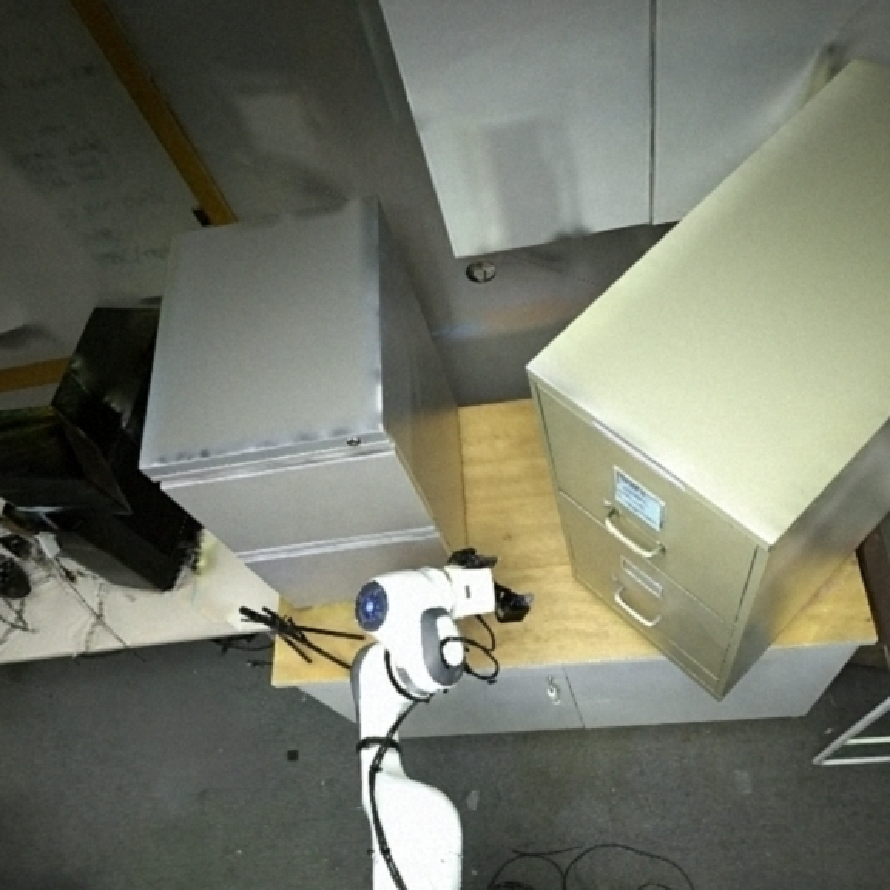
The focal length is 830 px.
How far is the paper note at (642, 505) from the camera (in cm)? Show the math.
Actual size ≈ 7.2 cm
Endpoints: (617, 485), (658, 518)
Size in the image = sqrt((658 - 617)^2 + (518 - 485)^2) = 53 px
Depth = focal length * actual size / size in the image = 830 * 7.2 / 53 = 112.8 cm
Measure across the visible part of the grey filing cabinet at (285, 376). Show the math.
Actual size ≈ 76.5 cm
Endpoints: (254, 219), (331, 602)
Size in the image = sqrt((331 - 254)^2 + (602 - 219)^2) = 391 px
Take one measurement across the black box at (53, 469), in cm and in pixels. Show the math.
Actual size ≈ 22.8 cm
Endpoints: (53, 512), (55, 410)
Size in the image = sqrt((55 - 53)^2 + (512 - 410)^2) = 102 px
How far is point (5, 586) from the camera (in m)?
2.197
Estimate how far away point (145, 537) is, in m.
2.018
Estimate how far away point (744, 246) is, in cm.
109.5
